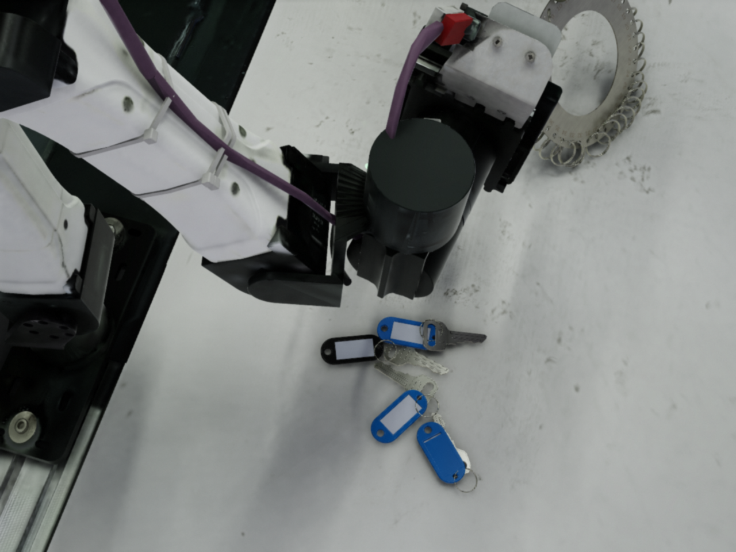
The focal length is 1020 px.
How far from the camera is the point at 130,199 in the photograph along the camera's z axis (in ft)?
2.780

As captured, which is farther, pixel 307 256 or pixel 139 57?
pixel 307 256

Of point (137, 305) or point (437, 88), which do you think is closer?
point (437, 88)

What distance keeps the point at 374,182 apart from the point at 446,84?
4.26 inches

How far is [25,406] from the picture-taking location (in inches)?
29.93

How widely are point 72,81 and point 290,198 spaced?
17.2cm

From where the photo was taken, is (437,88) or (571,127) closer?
(437,88)

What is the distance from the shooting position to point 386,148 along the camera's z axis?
543 mm

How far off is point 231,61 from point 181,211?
1.310 feet

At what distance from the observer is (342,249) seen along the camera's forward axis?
0.580 meters

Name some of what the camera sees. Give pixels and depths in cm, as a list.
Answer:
- grey round keyring [590, 127]: 86.5 cm
- blue key tag [401, 418]: 77.2 cm

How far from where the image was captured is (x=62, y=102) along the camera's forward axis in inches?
17.54

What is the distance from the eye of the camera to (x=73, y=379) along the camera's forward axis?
2.524 feet

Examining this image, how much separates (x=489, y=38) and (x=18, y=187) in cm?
27.0

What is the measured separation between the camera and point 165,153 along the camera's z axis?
0.494 metres

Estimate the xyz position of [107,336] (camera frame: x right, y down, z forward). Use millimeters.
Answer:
(-197, 45, 775)

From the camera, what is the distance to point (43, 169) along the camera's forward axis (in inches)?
23.30

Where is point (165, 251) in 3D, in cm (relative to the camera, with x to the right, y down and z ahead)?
(-16.4, -2.0, 82.9)
